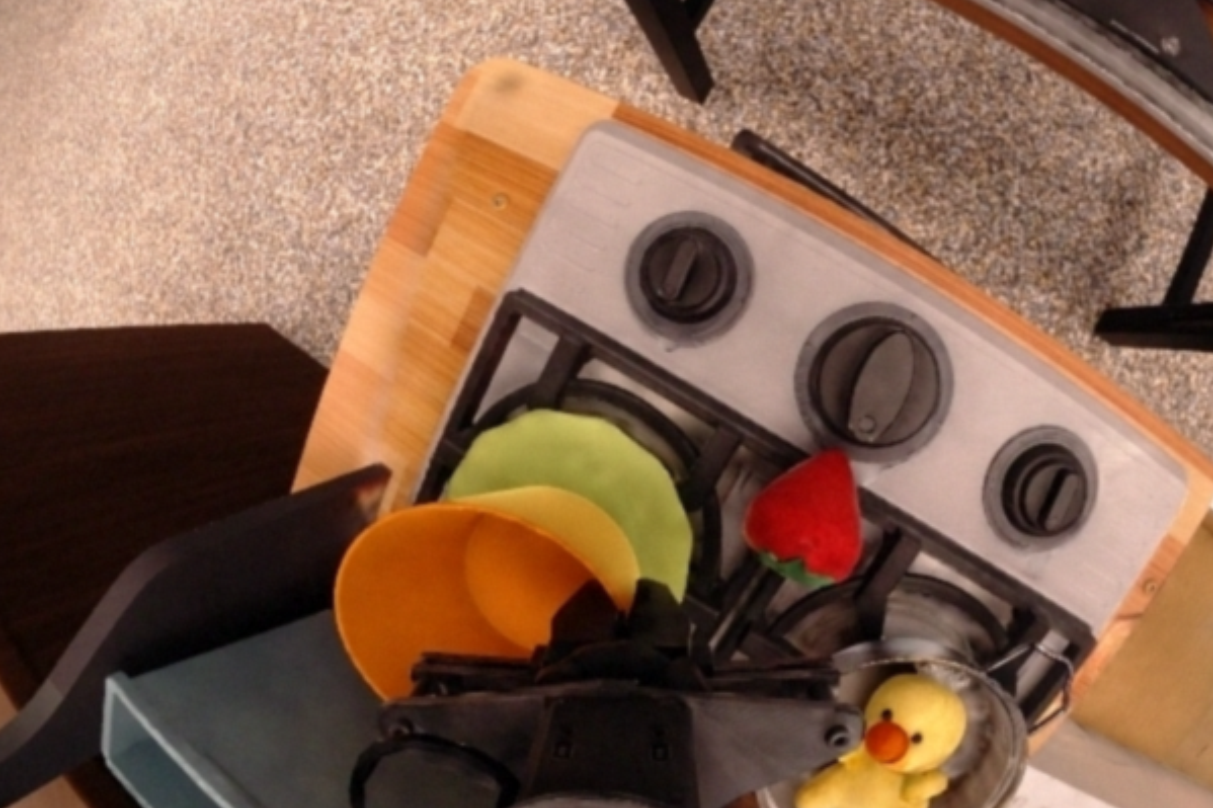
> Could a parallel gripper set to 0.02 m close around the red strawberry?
nope
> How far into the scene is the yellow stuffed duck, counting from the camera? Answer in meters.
Maybe 0.186 m.
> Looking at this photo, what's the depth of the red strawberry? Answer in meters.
I'd estimate 0.190 m.
